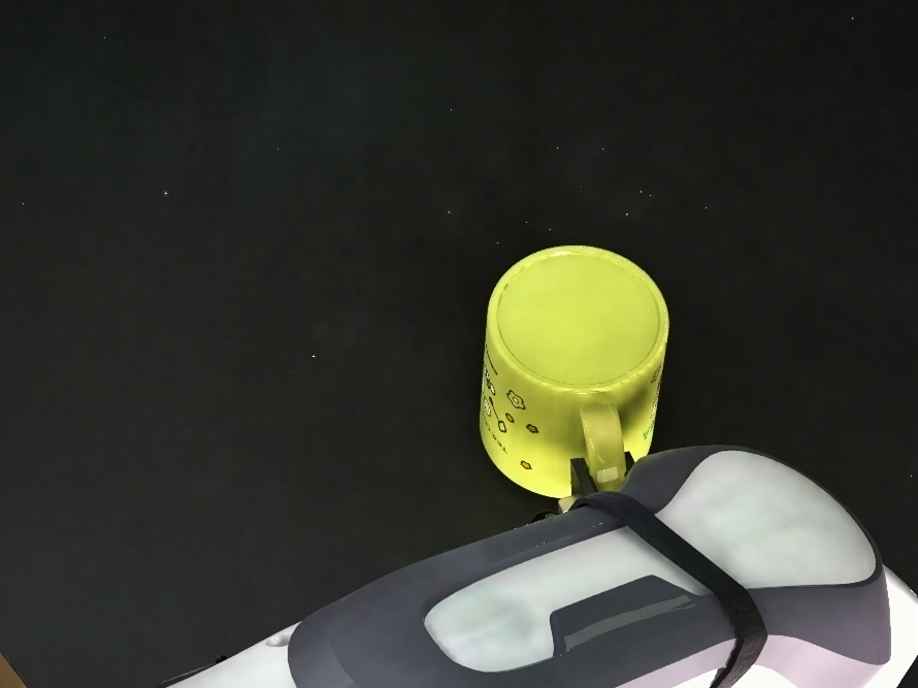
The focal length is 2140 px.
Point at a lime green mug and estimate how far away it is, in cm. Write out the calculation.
Position in the image: (608, 332)
Edge pixels: (552, 497), (588, 246)
Size in the image = sqrt((588 - 552)^2 + (497 - 246)^2) = 254 px
Real size: about 12.4 cm
Distance = focal length * real size / size in the image = 2140 * 12.4 / 254 = 104.5 cm
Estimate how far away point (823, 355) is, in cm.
109.2
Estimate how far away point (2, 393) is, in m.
1.080
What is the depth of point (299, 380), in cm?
108.4
